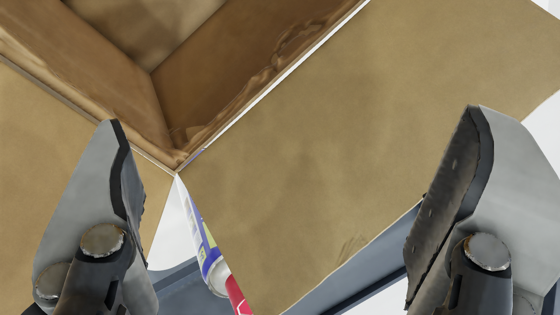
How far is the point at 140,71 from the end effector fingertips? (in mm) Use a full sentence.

Measured at the fingertips, my distance to the point at 140,71 is 307mm.

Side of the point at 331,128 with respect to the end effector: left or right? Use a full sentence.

To reach the point at 331,128, the hand has to go right.

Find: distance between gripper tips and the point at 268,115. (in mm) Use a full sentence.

The point at 268,115 sits 159mm from the gripper's fingertips.

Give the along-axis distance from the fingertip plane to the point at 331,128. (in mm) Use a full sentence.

To be level with the point at 331,128, the gripper must still advance 94mm.

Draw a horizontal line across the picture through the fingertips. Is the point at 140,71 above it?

Yes.

